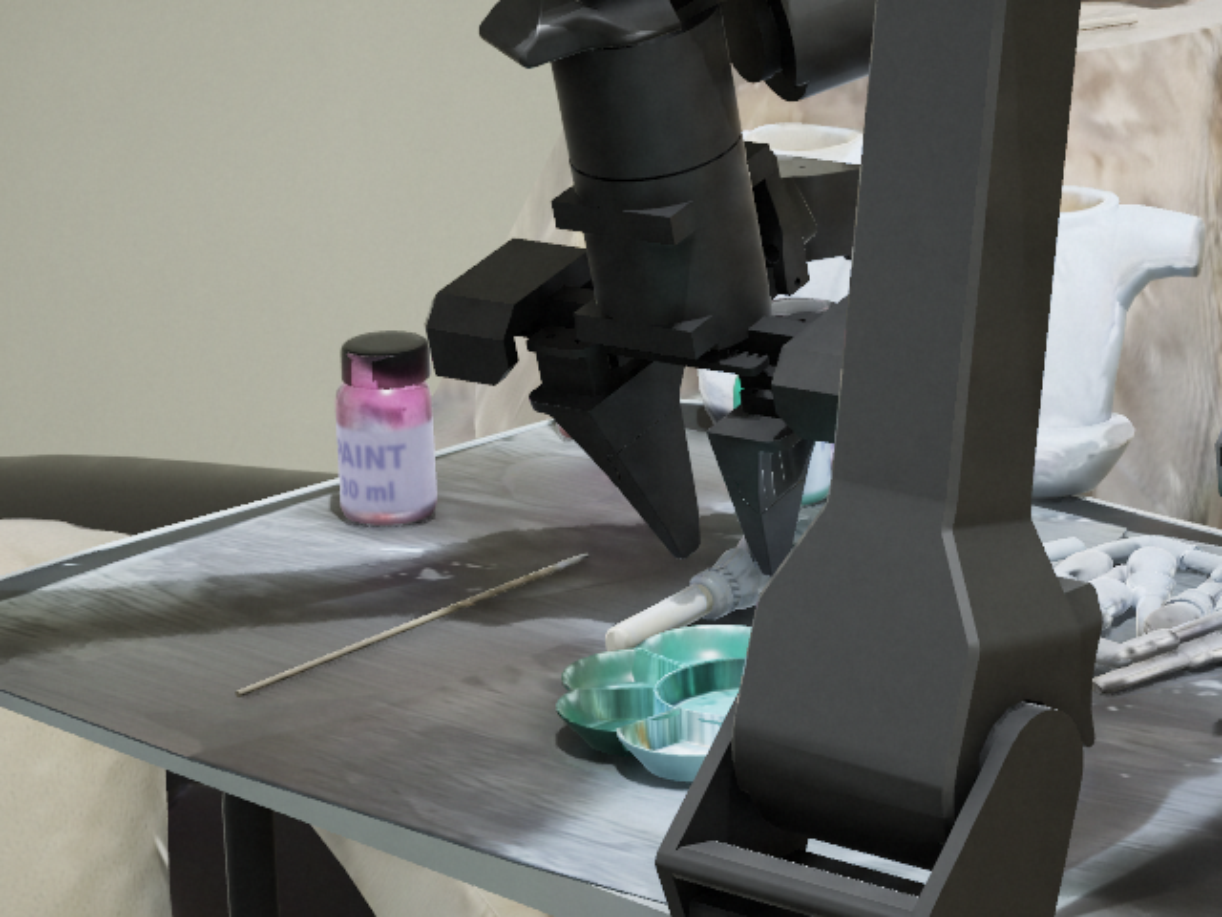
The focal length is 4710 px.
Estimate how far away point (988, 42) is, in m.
1.118
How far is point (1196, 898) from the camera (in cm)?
134.1
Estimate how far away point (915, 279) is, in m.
1.136
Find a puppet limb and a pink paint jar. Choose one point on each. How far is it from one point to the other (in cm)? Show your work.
Puppet limb: at (1159, 640), depth ≈ 152.0 cm
Pink paint jar: at (396, 469), depth ≈ 170.0 cm
Gap in the image plane ≈ 26.1 cm
Depth gap = 170.0 - 152.0 = 18.0 cm
Total distance = sqrt(gap in the image plane^2 + depth gap^2) = sqrt(26.1^2 + 18.0^2) = 31.7 cm
